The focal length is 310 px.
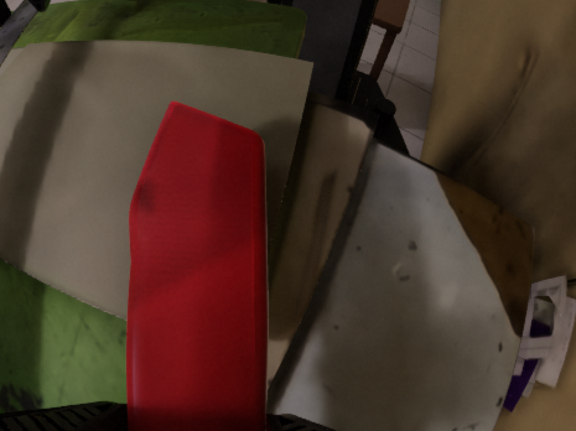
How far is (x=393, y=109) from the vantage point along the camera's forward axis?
0.685 m

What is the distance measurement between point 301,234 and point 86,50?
0.508ft

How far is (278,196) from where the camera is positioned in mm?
105

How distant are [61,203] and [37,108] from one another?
65 millimetres

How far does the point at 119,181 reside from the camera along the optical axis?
101 mm

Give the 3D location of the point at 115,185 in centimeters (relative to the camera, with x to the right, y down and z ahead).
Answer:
(-6.2, -1.1, 10.1)

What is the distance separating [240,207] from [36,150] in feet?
0.358

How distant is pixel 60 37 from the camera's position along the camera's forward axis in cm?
14.8

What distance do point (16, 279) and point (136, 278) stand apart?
83mm

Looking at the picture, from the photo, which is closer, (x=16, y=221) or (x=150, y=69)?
(x=16, y=221)

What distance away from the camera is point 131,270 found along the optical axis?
0.059 meters

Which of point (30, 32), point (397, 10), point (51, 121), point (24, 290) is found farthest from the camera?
point (397, 10)

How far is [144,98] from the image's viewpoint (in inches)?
4.65

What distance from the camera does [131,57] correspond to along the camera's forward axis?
0.129m

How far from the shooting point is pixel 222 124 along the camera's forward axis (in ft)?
0.245

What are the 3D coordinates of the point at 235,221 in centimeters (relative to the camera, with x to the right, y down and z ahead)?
(-1.1, 0.1, 6.6)

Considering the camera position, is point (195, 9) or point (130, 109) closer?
point (130, 109)
